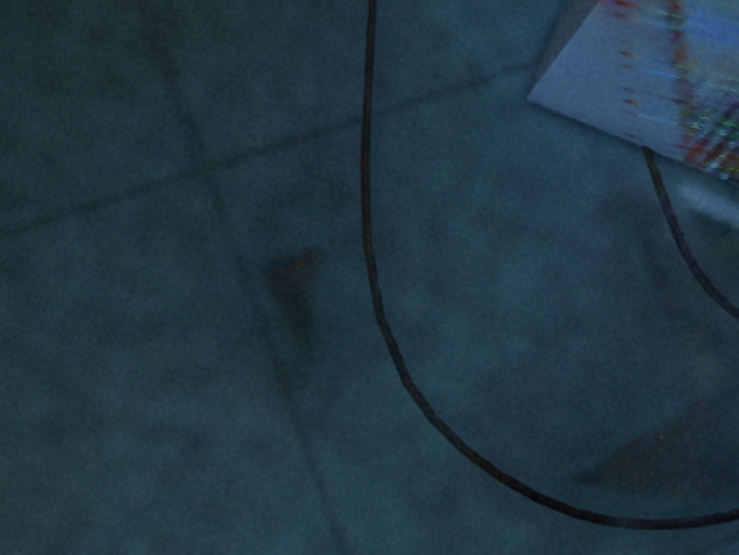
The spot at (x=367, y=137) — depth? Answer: The spot at (x=367, y=137) sits about 889 mm away.
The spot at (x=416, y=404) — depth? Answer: The spot at (x=416, y=404) sits about 863 mm away.
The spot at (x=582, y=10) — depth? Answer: The spot at (x=582, y=10) sits about 801 mm away.
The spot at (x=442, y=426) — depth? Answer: The spot at (x=442, y=426) sits about 859 mm away.
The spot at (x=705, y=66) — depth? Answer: The spot at (x=705, y=66) sits about 766 mm away.
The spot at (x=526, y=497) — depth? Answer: The spot at (x=526, y=497) sits about 860 mm away.
